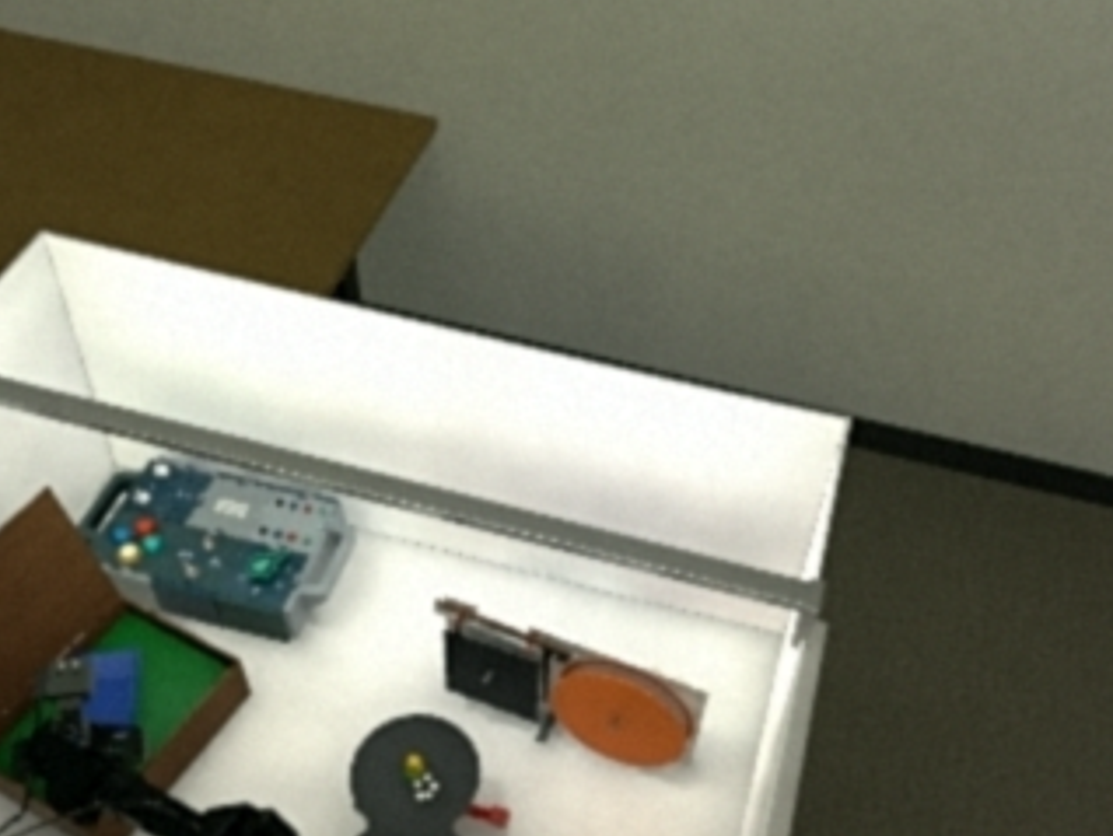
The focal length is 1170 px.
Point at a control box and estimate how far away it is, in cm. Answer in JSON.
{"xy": [225, 582], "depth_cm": 168.3}
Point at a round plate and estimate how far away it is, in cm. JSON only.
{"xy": [607, 697], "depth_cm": 151.0}
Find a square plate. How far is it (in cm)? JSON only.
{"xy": [463, 659], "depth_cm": 157.1}
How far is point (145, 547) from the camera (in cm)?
170.8
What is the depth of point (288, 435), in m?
1.73
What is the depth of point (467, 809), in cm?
146.2
